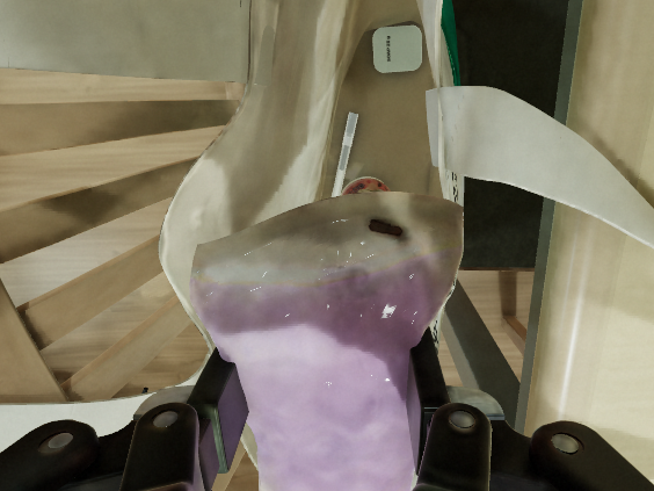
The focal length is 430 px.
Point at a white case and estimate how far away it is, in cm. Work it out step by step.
Location: (392, 56)
Edge pixels: (373, 50), (421, 47)
Size in pixels = √((421 - 373)² + (50 - 47)²) = 48 px
Physical size ≈ 5.2 cm
Distance from the camera = focal length · physical size / size in pixels = 430 · 5.2 / 48 = 46.6 cm
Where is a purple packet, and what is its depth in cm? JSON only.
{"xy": [315, 325], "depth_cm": 10.7}
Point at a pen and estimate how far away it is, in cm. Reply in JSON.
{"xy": [347, 135], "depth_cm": 50.2}
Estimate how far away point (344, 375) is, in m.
0.12
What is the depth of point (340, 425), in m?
0.13
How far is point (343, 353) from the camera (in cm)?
11.3
